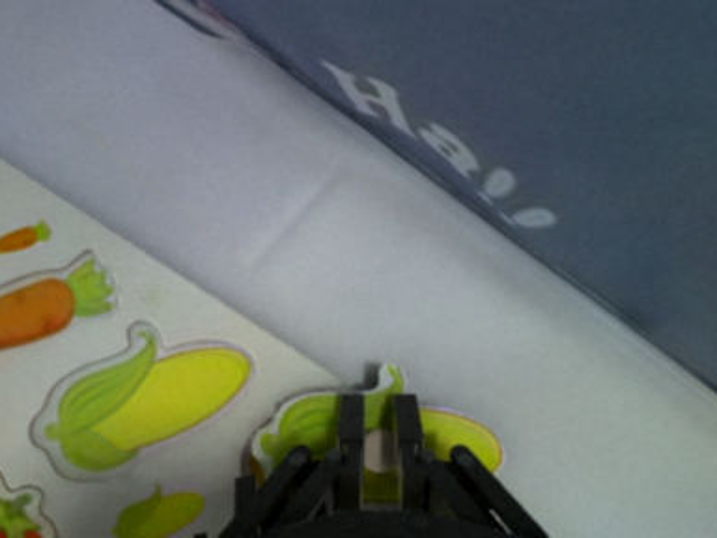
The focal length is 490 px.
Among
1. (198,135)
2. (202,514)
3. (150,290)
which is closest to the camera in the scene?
(202,514)

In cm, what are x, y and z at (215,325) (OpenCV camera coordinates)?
(-5.7, 2.3, 19.6)

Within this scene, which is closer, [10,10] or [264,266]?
[264,266]

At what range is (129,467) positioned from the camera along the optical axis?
7.32 inches

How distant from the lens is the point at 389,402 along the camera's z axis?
0.551ft

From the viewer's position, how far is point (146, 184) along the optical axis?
0.219 meters

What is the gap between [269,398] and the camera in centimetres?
18.9

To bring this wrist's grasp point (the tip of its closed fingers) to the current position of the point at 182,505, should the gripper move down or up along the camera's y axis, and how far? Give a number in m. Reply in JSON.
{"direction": "down", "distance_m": 0.037}

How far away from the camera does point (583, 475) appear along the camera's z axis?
18.5 cm

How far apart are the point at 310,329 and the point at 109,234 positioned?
9.4 cm

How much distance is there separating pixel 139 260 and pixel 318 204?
0.256ft

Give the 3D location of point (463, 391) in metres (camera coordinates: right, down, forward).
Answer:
(0.042, 0.049, 0.194)

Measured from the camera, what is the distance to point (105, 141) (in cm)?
22.4

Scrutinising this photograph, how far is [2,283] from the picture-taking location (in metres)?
0.202

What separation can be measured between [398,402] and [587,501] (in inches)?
3.56

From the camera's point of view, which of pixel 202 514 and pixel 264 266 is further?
pixel 264 266

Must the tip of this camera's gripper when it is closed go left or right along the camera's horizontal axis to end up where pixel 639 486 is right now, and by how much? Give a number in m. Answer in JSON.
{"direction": "right", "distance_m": 0.100}

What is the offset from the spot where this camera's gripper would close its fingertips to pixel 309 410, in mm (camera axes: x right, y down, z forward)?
(-24, -1, 5)

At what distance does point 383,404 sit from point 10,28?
0.825ft

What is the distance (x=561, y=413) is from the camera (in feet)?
0.626

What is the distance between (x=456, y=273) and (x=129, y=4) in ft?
0.678

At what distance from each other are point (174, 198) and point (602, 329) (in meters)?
0.190

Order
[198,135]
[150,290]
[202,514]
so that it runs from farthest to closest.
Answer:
[198,135], [150,290], [202,514]

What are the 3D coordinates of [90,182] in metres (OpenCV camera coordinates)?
(-0.119, -0.039, 0.219)

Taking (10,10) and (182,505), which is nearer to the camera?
(182,505)

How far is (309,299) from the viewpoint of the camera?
204 mm

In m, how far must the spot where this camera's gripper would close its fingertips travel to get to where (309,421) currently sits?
0.024
